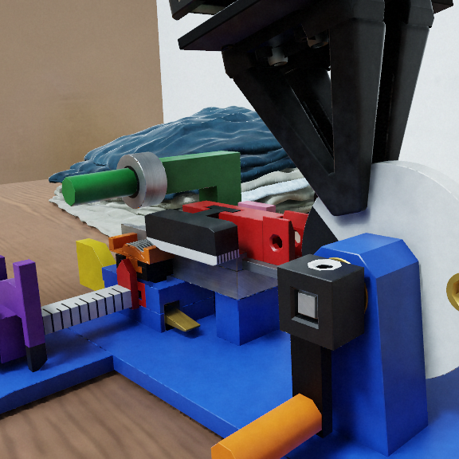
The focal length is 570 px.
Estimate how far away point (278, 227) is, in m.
0.27
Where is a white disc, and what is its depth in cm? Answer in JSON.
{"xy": [396, 203], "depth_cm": 21.0}
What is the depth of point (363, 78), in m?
0.20
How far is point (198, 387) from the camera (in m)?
0.25
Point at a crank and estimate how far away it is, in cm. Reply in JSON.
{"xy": [339, 306], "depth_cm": 18.2}
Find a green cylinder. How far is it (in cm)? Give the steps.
Location: (75, 189)
Endpoints: (62, 192), (137, 181)
Size in the image = √((137 - 62)² + (192 - 181)²) = 76 px
Physical size ≈ 3.9 cm
Distance = focal length · physical size / size in the image = 570 · 3.9 / 76 = 29.2 cm
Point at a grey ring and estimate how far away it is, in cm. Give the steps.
Location: (151, 194)
Endpoints: (137, 153), (147, 206)
Size in the image = √((147 - 137)² + (206 - 153)²) = 54 px
Physical size ≈ 2.9 cm
Distance = focal length · physical size / size in the image = 570 · 2.9 / 54 = 30.6 cm
